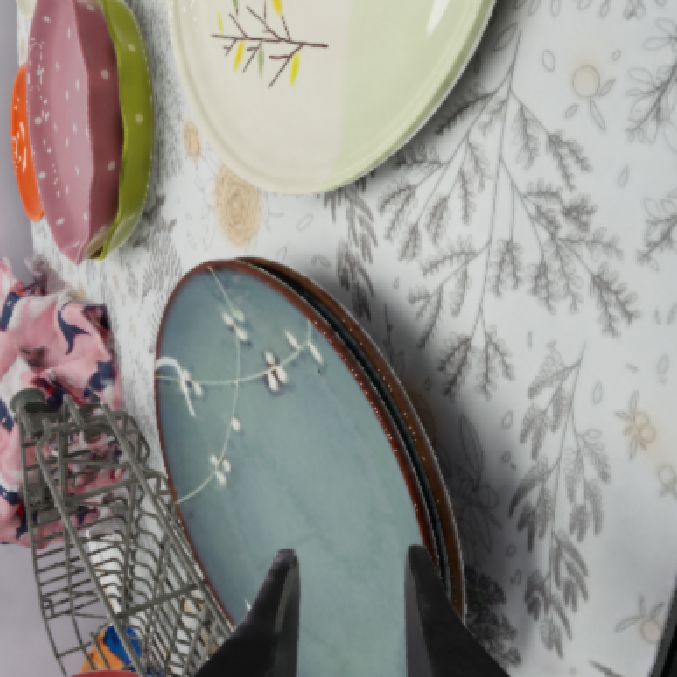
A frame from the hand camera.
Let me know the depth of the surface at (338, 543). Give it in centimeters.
approx. 27.2 cm
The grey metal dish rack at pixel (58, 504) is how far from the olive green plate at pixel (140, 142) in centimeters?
approx. 22.1 cm
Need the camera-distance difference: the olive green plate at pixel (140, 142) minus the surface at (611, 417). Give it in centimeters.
approx. 19.0 cm
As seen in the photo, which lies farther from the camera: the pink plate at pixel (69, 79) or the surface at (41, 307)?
the surface at (41, 307)
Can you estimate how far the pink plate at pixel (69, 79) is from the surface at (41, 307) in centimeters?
approx. 22.3 cm
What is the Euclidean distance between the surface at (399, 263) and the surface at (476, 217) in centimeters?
approx. 4.1 cm
